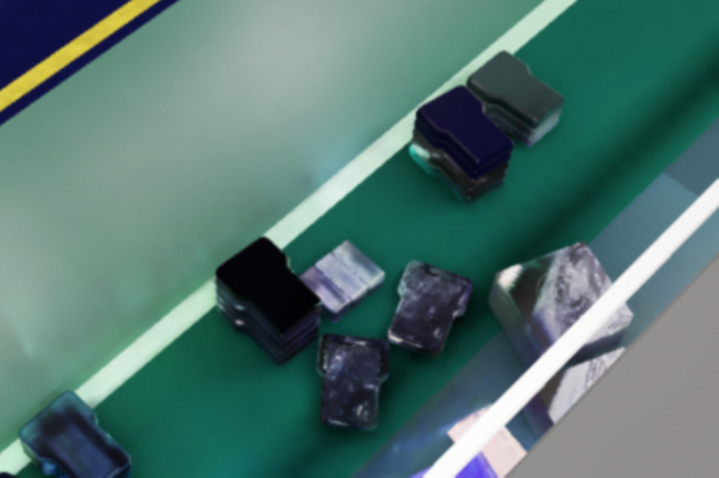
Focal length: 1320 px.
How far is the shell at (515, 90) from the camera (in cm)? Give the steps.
True size ≈ 14.6 cm
Edge pixels: (481, 65), (551, 117)
Apparent size = √((551 - 481)² + (117 - 65)²) = 87 px
Distance = focal length · true size / apparent size = 1320 · 14.6 / 87 = 221.5 cm
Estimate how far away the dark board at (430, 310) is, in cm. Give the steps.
True size ≈ 8.5 cm
Edge pixels: (401, 300), (454, 319)
Apparent size = √((454 - 401)² + (319 - 300)²) = 56 px
Distance = focal length · true size / apparent size = 1320 · 8.5 / 56 = 200.4 cm
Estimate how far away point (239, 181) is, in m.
2.174
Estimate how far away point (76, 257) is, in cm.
208.8
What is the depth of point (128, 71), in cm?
230.8
